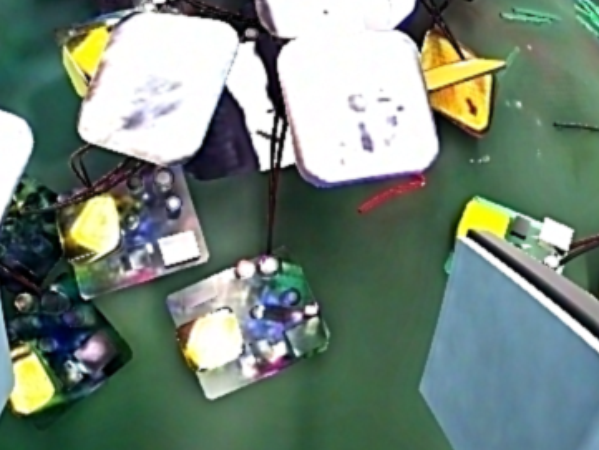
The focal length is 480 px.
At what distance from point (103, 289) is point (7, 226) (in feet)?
0.143

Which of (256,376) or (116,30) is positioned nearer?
(116,30)

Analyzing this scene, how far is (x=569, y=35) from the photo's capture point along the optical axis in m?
0.248

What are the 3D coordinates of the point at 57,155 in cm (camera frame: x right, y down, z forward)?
(-9.4, -3.0, 17.1)

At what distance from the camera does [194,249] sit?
164 millimetres

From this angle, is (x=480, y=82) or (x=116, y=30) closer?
(x=116, y=30)

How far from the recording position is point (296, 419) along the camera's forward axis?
0.166 meters

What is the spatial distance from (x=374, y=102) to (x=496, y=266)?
74mm

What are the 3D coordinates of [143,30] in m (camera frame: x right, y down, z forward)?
(-0.039, -0.053, 0.117)

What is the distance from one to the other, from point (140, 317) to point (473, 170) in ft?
0.504

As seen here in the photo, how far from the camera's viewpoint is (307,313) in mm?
173

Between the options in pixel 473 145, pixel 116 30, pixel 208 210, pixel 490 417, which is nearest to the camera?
pixel 490 417

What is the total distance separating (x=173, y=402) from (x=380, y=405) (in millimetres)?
78

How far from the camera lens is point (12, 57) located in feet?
0.584

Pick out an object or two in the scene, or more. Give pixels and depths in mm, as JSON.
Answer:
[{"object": "yellow flat bar", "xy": [465, 65], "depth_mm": 167}]

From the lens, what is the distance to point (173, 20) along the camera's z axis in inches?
4.54

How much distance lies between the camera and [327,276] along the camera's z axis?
0.594ft

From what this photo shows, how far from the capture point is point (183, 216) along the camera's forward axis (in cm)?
17.3
